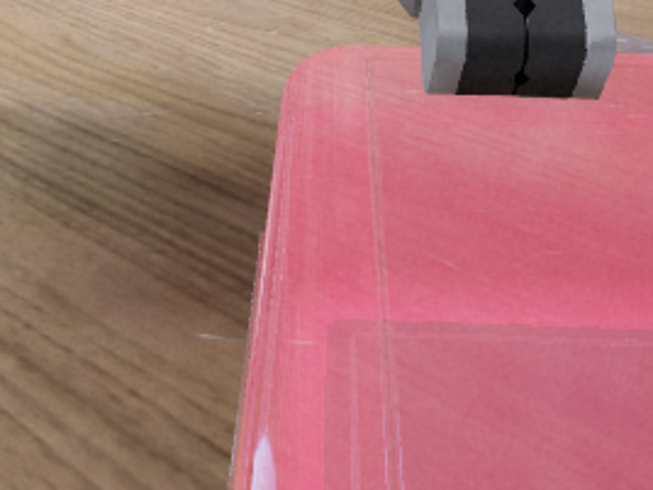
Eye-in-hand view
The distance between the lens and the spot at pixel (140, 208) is 37 centimeters.
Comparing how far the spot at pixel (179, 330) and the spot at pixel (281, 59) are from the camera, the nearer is the spot at pixel (179, 330).
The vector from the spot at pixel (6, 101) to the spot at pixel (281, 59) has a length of 10 centimeters.
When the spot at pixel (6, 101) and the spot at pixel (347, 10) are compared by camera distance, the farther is the spot at pixel (347, 10).
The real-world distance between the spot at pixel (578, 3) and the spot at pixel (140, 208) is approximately 15 centimeters.
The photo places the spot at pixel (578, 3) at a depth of 25 centimeters.
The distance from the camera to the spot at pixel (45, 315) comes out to 31 centimeters.
